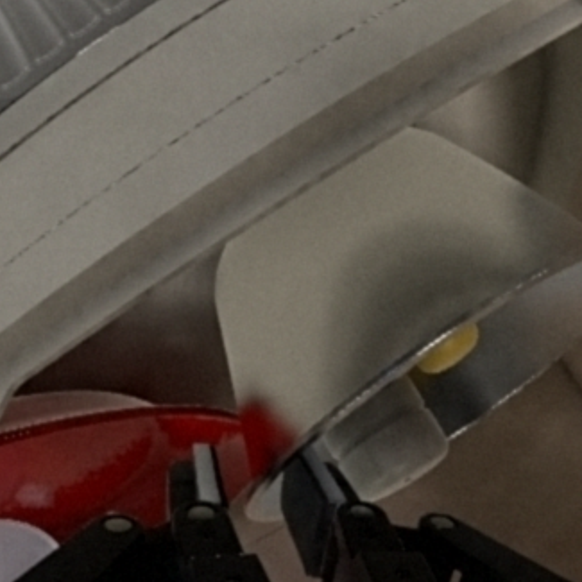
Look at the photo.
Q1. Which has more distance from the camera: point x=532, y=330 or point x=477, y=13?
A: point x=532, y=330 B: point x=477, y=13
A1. A

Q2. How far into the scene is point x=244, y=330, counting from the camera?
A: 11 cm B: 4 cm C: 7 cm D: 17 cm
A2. D

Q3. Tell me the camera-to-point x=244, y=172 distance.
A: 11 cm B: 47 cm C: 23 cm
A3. A

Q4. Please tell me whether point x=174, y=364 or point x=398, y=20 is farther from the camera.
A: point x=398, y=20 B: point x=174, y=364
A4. B

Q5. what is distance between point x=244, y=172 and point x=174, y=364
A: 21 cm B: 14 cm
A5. B

